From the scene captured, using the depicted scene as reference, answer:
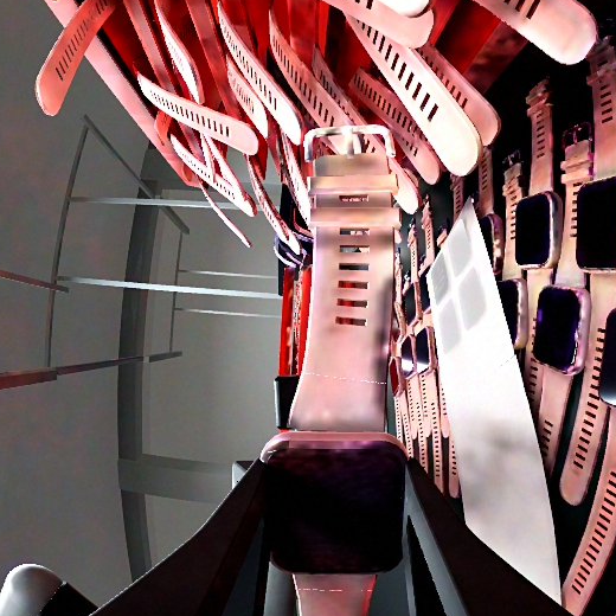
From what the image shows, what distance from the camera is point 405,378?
41.7 centimetres

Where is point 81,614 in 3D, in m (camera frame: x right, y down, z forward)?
(-0.258, 0.345, 0.294)

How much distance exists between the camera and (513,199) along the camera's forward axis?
0.738 feet

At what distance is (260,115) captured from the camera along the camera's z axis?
171 mm

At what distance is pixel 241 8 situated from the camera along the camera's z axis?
0.155 m

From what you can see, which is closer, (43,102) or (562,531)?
(43,102)

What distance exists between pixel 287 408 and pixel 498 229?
0.200 m

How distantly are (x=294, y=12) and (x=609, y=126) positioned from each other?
0.165 metres

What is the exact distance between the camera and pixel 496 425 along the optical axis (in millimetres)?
222

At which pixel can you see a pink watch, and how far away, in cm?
[338,506], 9.1 cm

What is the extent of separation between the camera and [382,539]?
0.296 ft

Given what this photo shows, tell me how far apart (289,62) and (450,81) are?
7.3cm

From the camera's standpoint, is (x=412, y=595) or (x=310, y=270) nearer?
(x=412, y=595)

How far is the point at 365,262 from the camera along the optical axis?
9.9cm

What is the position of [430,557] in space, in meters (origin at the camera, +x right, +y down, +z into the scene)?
(0.022, 0.049, 0.062)

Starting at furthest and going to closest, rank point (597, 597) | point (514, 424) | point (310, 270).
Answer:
point (310, 270) → point (514, 424) → point (597, 597)

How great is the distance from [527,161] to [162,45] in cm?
25.3

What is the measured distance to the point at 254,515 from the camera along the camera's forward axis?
7.7 centimetres
